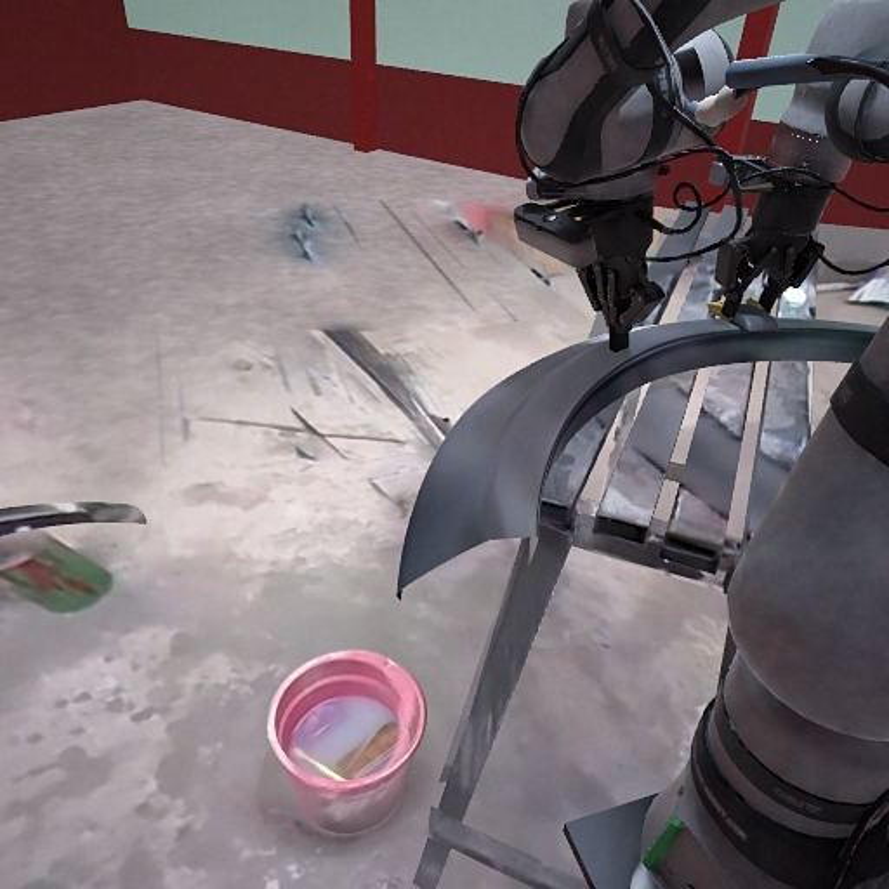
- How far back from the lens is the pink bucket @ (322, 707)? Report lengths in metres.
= 1.460
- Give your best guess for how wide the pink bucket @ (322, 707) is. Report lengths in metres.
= 0.272
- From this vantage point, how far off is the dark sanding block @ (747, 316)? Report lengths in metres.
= 0.928
